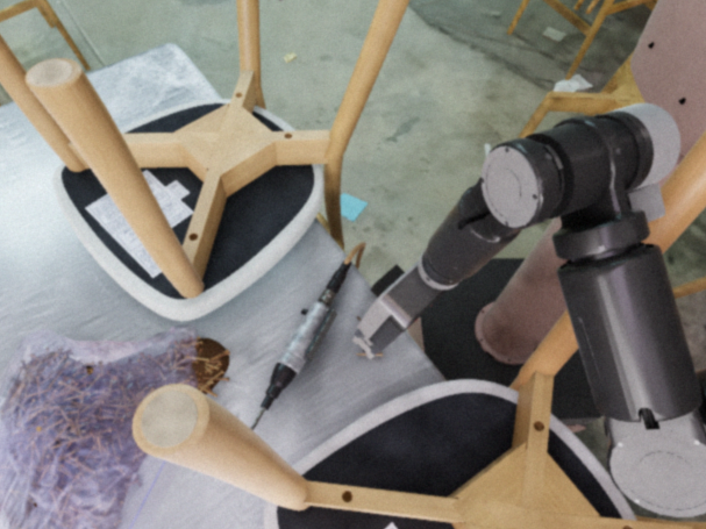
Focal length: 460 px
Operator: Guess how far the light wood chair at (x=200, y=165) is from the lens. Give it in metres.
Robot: Roughly 0.78 meters
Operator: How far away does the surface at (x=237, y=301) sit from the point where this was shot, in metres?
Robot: Roughly 0.78 meters
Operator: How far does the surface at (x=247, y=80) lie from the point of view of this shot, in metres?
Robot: Roughly 0.89 meters
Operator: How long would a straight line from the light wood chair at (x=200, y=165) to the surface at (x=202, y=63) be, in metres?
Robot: Roughly 1.72 meters
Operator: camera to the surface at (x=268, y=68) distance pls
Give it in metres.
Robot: Roughly 2.23 meters
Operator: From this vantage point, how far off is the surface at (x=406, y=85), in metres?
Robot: Roughly 2.21 meters
